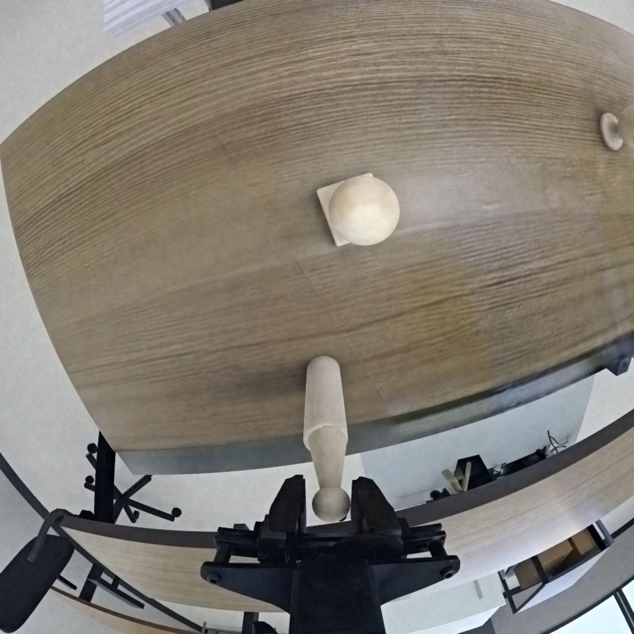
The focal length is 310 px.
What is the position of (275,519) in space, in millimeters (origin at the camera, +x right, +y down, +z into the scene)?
(-17, 84, 111)

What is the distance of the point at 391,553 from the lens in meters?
0.095

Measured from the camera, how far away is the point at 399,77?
0.186 m

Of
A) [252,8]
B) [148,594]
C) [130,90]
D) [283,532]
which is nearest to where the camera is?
[283,532]

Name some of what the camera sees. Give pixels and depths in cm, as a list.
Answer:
- light wooden ball [350,216]: 15.7 cm
- tall thick wooden cylinder [330,404]: 20.4 cm

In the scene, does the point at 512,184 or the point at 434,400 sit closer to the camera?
the point at 512,184

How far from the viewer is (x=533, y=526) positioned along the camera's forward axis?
183mm

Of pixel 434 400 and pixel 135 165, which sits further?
pixel 434 400

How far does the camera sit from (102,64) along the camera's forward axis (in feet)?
0.548

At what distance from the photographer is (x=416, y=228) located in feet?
0.754

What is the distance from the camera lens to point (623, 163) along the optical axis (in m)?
0.194

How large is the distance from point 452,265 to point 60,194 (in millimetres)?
362

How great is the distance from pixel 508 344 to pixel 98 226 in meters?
0.399

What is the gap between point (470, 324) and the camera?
0.851ft

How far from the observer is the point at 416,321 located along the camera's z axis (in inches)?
10.15

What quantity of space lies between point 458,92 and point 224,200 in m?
0.208

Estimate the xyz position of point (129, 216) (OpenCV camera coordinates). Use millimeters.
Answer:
(-158, -85, 221)

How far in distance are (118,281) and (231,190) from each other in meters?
0.132
